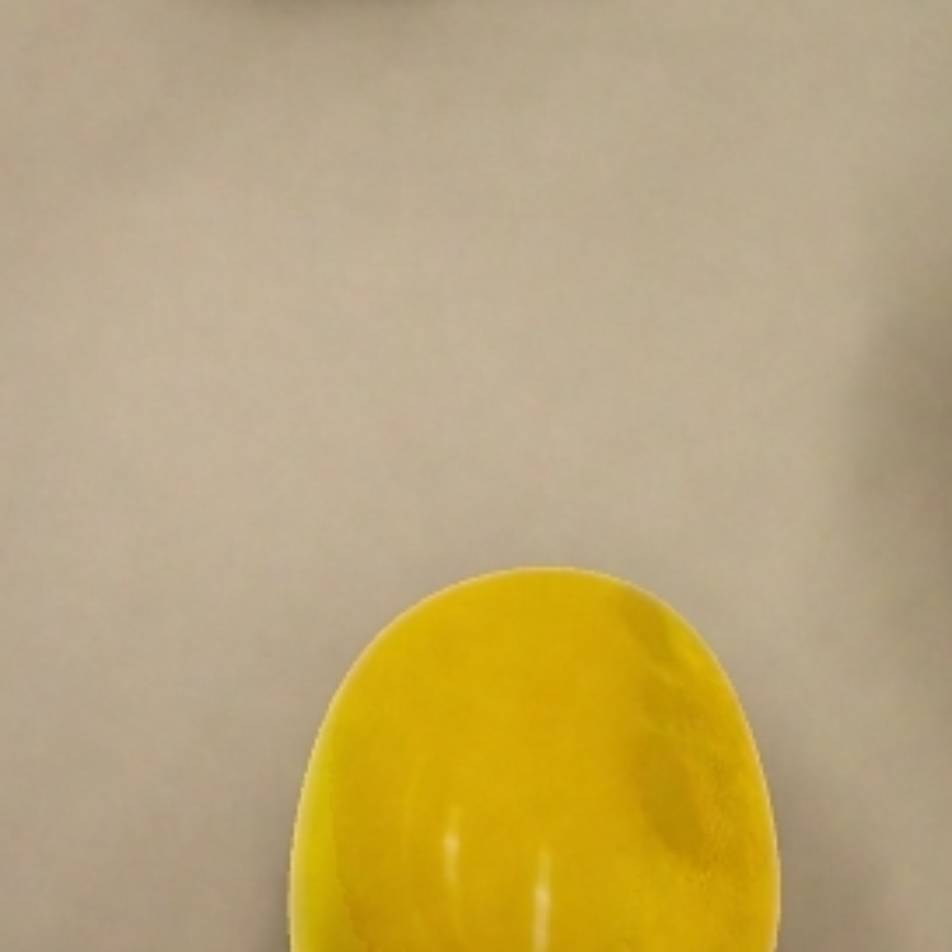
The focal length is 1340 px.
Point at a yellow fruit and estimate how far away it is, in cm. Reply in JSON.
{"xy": [449, 915], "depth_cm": 11.6}
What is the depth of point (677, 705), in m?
0.137
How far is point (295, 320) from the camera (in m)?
0.248
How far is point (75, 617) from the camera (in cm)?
20.4
